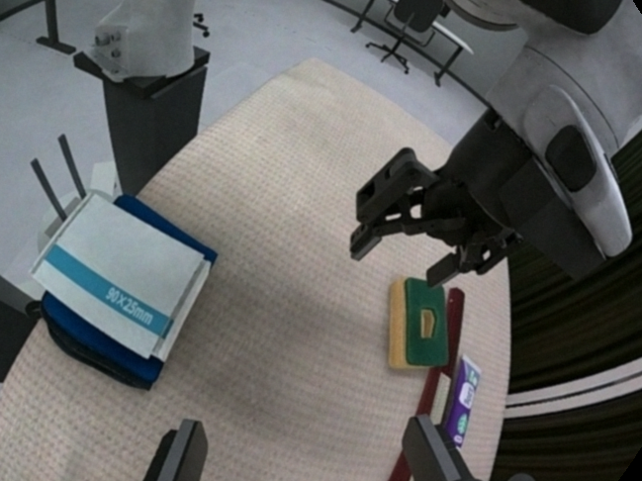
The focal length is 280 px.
The Euclidean distance from the gripper fingertips to the yellow green sponge near [424, 348] is 23.0 centimeters.
The Euclidean distance from the gripper fingertips to the purple toothpaste tube near [461, 406] is 29.3 centimeters.
Lining up the fingers on the white box near [140, 314] means moving them 11.9 centimeters left and 0.5 centimeters up.
The displacement from the fingertips to pixel [318, 474] in the end-effector frame is 1.9 centimeters right, 16.9 centimeters down and 7.2 centimeters forward.
Of pixel [407, 396] and pixel [234, 144], the one closer to the gripper's fingertips is pixel [407, 396].
Looking down the gripper's axis, the fingertips are behind the white box near [140, 314] by 8.7 centimeters.
